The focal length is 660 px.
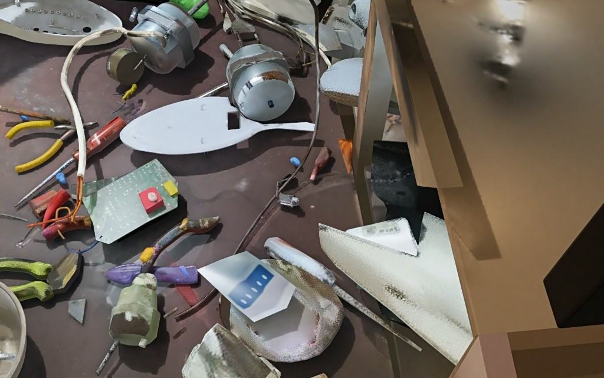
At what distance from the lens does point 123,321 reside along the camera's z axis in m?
0.73

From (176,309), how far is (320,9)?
0.57 metres

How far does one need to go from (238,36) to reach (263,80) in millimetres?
156

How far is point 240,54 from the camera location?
0.91 metres

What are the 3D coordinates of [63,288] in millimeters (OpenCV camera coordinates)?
(-283, 118, 788)

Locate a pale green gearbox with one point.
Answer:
(142,322)

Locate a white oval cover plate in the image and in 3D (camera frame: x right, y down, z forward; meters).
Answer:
(211, 133), at (-0.122, -0.075, 0.892)

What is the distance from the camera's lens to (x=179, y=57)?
94.8 cm

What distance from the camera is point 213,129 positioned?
896 millimetres

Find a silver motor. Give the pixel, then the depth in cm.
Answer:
(256, 87), 87.2 cm

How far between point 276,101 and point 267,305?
29.7 cm

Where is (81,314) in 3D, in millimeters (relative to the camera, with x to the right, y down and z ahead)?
(-260, 148, 782)

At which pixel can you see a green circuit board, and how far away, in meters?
(124, 217), 0.824 meters

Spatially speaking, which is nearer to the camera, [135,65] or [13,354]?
[13,354]

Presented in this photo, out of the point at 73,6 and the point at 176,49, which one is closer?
the point at 176,49

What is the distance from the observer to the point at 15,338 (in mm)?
766

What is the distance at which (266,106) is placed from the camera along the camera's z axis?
90.0 centimetres

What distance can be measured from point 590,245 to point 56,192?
27.71 inches

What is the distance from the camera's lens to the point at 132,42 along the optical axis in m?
0.94

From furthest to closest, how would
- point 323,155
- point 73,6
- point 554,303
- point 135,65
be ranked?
point 73,6, point 135,65, point 323,155, point 554,303

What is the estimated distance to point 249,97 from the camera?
0.88 m

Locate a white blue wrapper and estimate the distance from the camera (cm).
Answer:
(265, 296), 74.1 cm

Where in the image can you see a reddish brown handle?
[77, 224]
